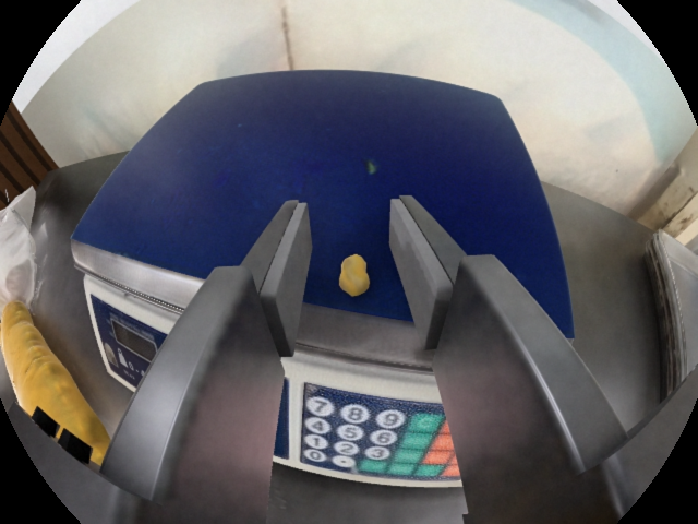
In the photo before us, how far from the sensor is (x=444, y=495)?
131mm

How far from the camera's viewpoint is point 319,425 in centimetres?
11.4

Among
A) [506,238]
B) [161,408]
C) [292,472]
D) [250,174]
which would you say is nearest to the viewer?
[161,408]

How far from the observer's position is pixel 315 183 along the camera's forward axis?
0.12 meters

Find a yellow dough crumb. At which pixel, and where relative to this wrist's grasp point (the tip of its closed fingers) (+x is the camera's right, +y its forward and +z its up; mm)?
(350,277), offset (0, 2, -19)

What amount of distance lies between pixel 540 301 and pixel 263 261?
0.11 m

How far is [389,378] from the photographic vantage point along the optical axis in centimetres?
10.3

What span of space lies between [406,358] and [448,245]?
0.05 meters

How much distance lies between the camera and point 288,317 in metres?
0.05

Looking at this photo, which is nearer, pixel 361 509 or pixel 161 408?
pixel 161 408

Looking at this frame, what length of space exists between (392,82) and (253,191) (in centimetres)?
15.4

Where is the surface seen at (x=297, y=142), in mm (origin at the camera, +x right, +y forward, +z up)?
(-30, 135, 69)

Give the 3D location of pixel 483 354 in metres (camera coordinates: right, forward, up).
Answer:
(0.018, 0.031, -0.013)

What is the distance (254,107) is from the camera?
6.37 inches

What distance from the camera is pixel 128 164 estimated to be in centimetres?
14.4

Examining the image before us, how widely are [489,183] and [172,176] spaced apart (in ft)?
0.61

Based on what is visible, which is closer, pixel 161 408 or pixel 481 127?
pixel 161 408

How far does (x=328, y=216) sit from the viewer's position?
109 millimetres
